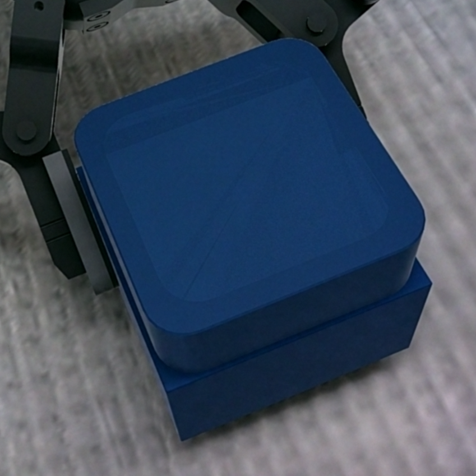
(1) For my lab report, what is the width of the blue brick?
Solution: Maybe 2.5 in.
